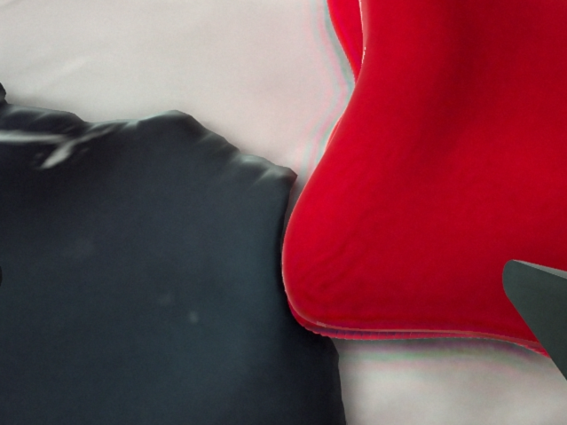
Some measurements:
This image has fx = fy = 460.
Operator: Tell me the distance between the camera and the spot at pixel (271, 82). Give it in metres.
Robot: Approx. 0.267m.
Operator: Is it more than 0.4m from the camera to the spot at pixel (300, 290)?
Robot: No.
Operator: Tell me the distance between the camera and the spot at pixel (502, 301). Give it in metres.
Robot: Approx. 0.158m.
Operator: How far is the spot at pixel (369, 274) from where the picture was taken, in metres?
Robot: Approx. 0.156m.
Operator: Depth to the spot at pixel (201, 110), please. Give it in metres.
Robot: Approx. 0.246m.
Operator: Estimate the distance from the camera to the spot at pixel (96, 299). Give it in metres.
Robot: Approx. 0.181m.
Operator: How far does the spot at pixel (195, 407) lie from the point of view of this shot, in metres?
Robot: Approx. 0.163m.
